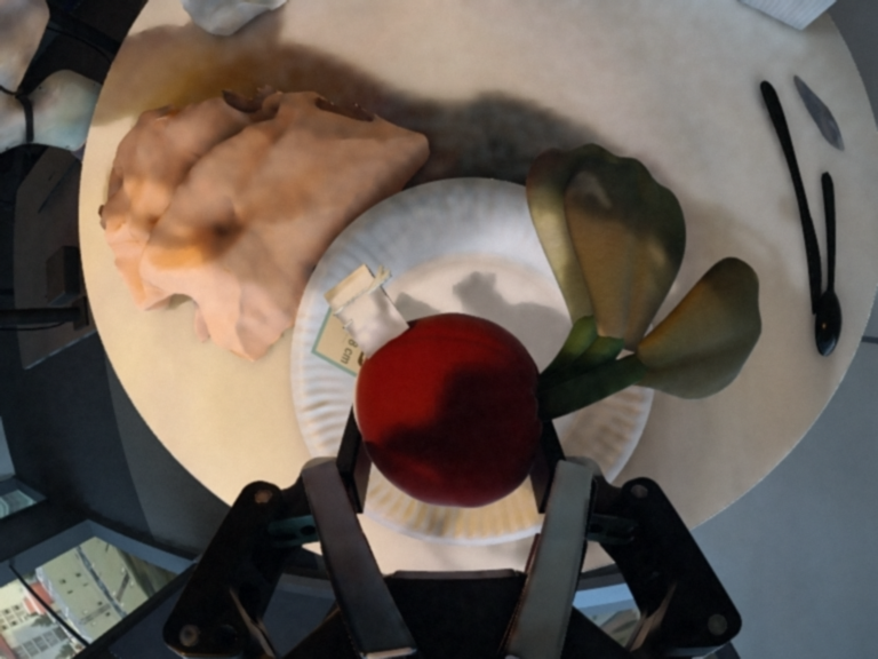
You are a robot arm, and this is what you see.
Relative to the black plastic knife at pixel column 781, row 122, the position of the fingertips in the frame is lower.
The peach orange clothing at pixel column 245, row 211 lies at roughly 205 mm from the camera.
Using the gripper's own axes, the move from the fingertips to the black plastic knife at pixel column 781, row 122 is 262 mm right, 159 mm up and 115 mm forward.
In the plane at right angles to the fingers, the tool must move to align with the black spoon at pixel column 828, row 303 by 290 mm right and 34 mm up.
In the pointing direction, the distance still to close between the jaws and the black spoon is 50 mm.
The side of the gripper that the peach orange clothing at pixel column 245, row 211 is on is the left.
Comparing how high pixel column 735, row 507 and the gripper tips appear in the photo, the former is lower.
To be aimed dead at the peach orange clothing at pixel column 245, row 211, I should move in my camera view up.
